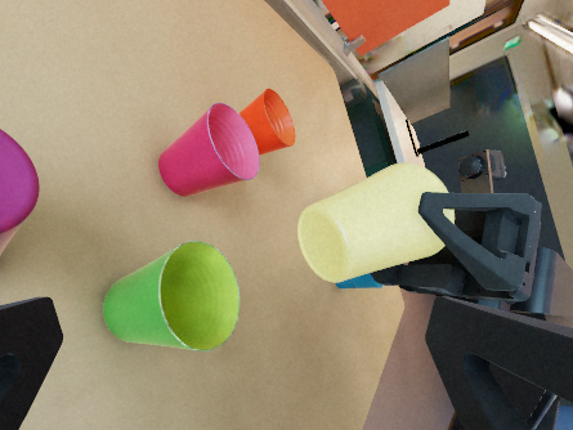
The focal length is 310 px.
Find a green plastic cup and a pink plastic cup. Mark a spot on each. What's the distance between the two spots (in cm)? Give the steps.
Green plastic cup: pixel (186, 295), depth: about 26.8 cm
Pink plastic cup: pixel (205, 168), depth: about 28.4 cm
Gap across the image: about 11.6 cm
Depth gap = 28.4 - 26.8 = 1.6 cm
Straight-line distance = sqrt(gap across the image^2 + depth gap^2) = sqrt(11.6^2 + 1.6^2) = 11.7 cm
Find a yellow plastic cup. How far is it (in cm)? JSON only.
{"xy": [366, 243], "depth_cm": 18.8}
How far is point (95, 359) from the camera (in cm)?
22.8
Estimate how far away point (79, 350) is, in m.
0.220
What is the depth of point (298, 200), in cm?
59.0
